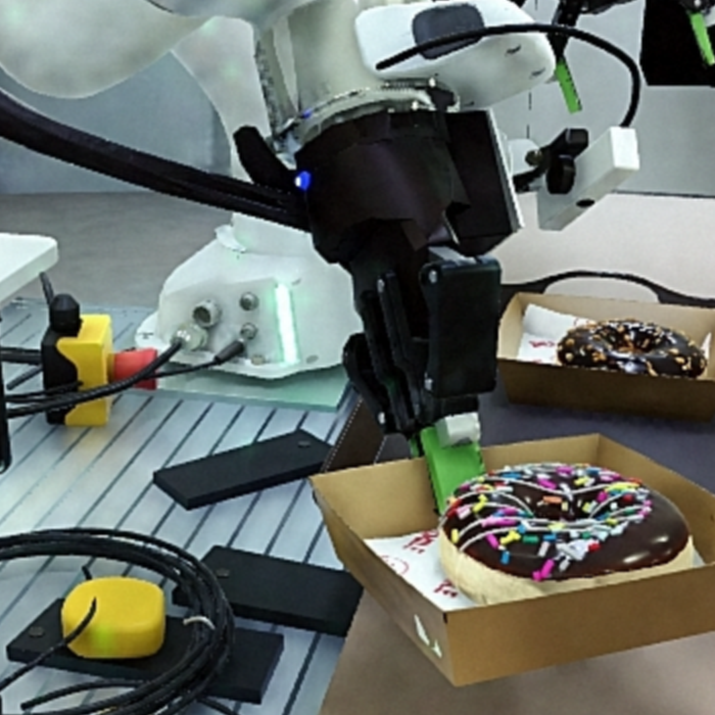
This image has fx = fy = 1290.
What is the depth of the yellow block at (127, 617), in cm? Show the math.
Actual span ~ 6.3 cm
Opposite edges: (61, 617), (164, 617)
Apparent span = 164 - 61 = 103 px
Depth = focal length * actual span / apparent span = 1290 * 6.3 / 103 = 78.9 cm
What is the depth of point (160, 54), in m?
0.604
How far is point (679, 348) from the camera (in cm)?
81.8
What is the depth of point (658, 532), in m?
0.480
